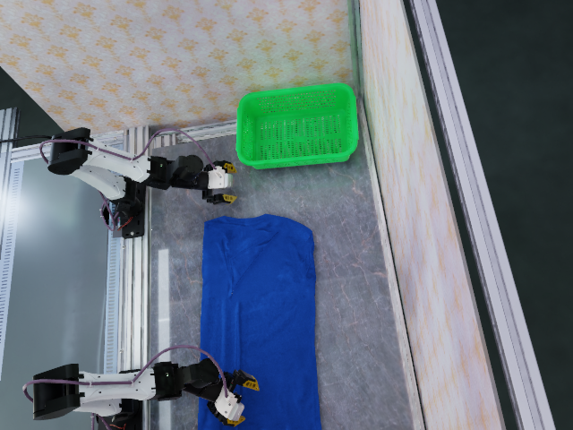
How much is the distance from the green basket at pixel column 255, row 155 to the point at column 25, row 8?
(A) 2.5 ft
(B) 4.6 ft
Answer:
(A) 2.5 ft
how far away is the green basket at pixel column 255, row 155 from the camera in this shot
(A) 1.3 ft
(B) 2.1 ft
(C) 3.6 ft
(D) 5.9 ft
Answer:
(D) 5.9 ft
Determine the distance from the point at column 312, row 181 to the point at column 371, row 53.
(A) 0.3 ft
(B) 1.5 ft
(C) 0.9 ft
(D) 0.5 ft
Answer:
(B) 1.5 ft
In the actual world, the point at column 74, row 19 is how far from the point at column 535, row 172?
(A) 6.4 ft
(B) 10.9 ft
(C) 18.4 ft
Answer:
(A) 6.4 ft
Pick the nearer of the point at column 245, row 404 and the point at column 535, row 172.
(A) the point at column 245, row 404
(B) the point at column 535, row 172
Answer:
(A) the point at column 245, row 404
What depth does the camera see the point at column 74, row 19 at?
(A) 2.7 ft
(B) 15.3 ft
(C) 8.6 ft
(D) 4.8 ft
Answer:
(D) 4.8 ft
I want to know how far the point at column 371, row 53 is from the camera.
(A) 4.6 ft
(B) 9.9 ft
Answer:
(A) 4.6 ft
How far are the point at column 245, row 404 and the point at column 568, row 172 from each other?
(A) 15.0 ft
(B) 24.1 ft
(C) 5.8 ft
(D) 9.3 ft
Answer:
(C) 5.8 ft
